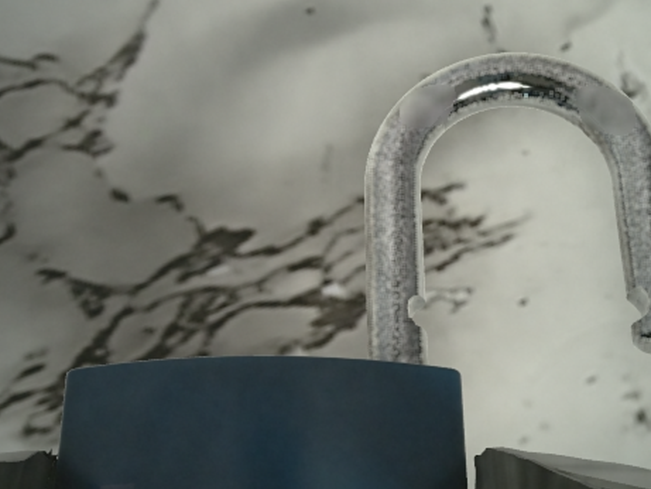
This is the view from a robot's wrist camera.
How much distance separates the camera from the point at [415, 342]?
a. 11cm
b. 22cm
a
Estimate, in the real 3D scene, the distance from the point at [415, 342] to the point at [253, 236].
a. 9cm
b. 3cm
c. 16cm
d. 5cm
d
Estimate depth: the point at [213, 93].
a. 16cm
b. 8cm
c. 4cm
a
